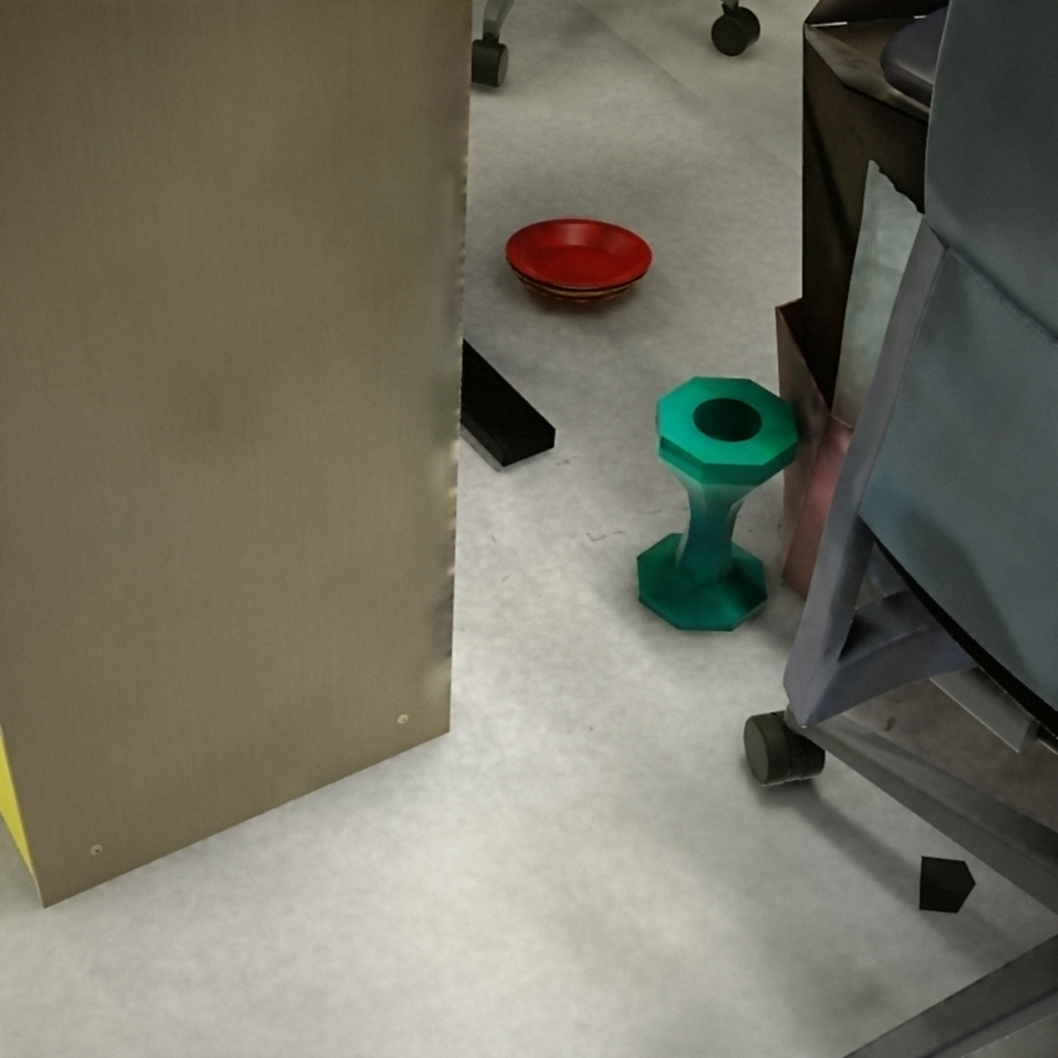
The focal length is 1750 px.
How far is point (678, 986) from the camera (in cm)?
141.2
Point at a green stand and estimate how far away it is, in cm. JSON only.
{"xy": [719, 588], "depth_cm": 171.1}
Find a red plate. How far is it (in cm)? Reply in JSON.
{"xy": [590, 247], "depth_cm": 215.1}
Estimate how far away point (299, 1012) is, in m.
1.377
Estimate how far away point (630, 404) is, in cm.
195.9
